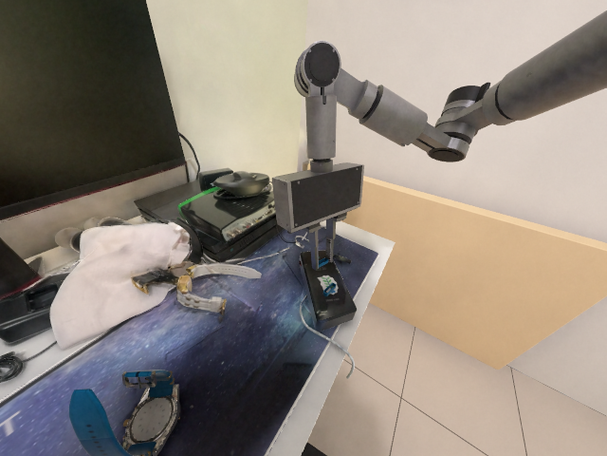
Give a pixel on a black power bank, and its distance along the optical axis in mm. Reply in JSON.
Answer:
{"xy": [324, 313], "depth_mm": 353}

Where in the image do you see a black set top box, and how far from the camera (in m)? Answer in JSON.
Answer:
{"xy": [239, 220], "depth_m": 0.438}

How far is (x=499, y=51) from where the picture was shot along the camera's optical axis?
2.056 ft

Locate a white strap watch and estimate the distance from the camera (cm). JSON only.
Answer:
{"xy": [188, 300], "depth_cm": 35.4}

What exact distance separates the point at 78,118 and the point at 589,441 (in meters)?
1.881

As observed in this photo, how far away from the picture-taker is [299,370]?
0.309m

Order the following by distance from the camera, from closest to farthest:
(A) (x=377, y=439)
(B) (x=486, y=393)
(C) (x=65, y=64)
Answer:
1. (C) (x=65, y=64)
2. (A) (x=377, y=439)
3. (B) (x=486, y=393)

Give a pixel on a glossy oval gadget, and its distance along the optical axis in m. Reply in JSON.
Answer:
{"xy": [239, 182], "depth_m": 0.488}

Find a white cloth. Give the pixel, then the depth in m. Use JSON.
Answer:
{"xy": [106, 255], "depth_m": 0.382}

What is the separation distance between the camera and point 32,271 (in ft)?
1.236

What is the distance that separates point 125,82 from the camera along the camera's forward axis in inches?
13.25

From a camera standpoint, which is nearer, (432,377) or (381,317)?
(432,377)

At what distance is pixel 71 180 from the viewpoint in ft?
1.051

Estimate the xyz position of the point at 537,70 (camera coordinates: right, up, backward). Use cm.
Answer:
(25.8, 17.3, -23.3)

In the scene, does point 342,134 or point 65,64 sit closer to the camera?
point 65,64

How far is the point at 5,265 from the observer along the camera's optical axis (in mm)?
338

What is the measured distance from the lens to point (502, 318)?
3.013ft

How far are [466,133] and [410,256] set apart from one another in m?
0.758

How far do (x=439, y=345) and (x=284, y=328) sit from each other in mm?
1170

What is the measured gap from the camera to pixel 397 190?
91.1 cm

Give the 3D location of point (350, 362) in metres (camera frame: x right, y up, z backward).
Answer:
(0.227, -0.650, -1.021)

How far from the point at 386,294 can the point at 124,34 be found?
1.338 metres

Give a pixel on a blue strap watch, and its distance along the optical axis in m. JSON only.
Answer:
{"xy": [161, 407], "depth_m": 0.251}
